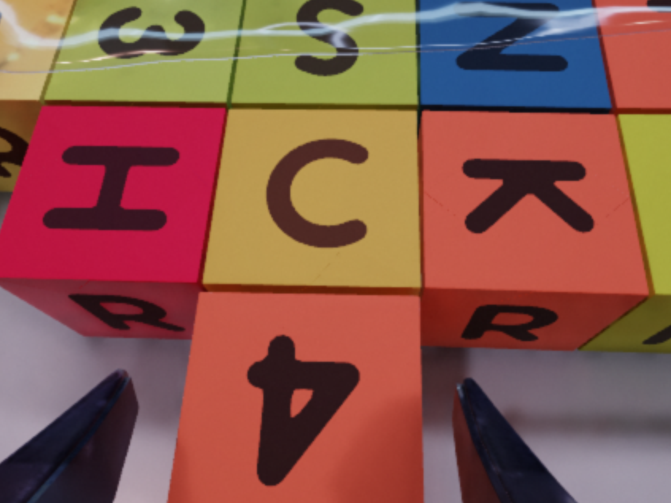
Which has the larger distance to the camera, the orange block at x=268, y=387 or the spot at x=527, y=360?
The spot at x=527, y=360 sits farther back.

Which has the larger distance to the camera, the spot at x=178, y=69 or the spot at x=659, y=303?
The spot at x=178, y=69 sits farther back.

Which has the larger distance to the camera, the spot at x=330, y=370 or the spot at x=157, y=418?
The spot at x=157, y=418 sits farther back.

Depth estimate for the red block at x=138, y=268, please.
About 12.7cm.

What is the distance between the red block at x=138, y=268 and the orange block at x=268, y=387, measured point to point?
roughly 4.1cm

Distance of the spot at x=443, y=292 from the lens?
Somewhere near 12.4cm.

